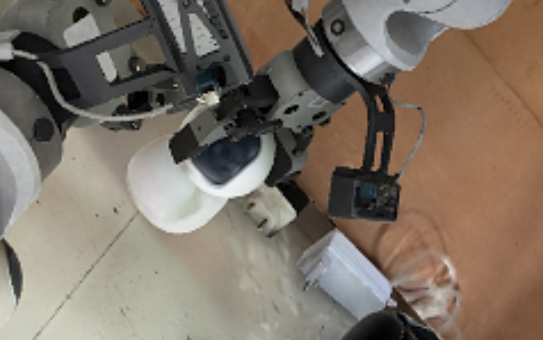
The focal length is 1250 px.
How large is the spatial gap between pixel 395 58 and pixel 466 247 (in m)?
0.398

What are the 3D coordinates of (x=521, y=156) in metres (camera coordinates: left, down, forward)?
(-0.253, -0.014, 1.261)

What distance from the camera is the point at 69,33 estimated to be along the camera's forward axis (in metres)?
0.689

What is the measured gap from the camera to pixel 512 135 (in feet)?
4.131

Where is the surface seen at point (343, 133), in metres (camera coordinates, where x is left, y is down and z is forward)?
(-0.072, -0.036, 1.253)

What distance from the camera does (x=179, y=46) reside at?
2.086 feet

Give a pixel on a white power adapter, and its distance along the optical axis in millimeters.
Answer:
[325,268], 1196 millimeters

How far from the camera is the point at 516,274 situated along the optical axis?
1273mm

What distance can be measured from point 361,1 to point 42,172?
33.6cm

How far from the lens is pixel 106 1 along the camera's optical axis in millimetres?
700

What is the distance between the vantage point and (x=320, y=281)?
48.96 inches

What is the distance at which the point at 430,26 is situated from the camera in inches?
37.99

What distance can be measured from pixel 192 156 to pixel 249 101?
0.231 feet

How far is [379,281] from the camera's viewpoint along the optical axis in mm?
1236
